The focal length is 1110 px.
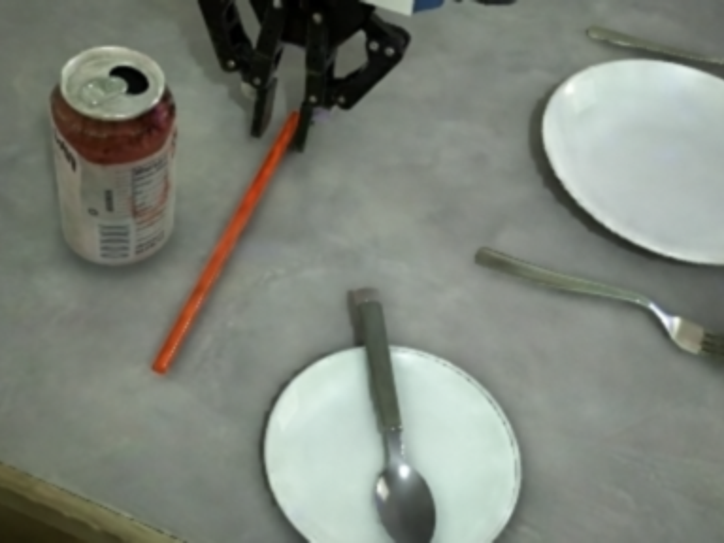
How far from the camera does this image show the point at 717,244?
738 mm

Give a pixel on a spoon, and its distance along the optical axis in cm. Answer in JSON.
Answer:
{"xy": [417, 525], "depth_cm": 57.8}

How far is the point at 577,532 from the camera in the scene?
598 mm

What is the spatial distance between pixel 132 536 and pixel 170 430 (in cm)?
6.4

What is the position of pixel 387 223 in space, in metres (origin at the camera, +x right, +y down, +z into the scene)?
(0.017, -0.031, 0.720)

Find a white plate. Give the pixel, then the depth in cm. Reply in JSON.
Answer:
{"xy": [638, 136], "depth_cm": 80.1}

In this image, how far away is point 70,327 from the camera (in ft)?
2.08

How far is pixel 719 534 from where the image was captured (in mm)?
609

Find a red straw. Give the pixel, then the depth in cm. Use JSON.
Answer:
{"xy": [257, 191], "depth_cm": 71.0}

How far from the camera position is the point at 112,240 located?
63.8 centimetres

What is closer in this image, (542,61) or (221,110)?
(221,110)

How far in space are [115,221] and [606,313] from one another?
0.31 meters

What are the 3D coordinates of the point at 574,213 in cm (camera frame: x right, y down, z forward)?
(14.4, -3.9, 74.9)

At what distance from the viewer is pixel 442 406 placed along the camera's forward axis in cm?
62.8

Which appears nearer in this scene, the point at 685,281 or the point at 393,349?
the point at 393,349

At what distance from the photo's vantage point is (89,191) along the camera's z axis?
60.7 cm

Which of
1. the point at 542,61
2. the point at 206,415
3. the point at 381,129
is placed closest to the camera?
the point at 206,415

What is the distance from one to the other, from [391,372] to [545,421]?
3.85 inches

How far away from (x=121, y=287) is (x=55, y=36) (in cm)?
23.0

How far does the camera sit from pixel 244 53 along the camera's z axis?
707 millimetres
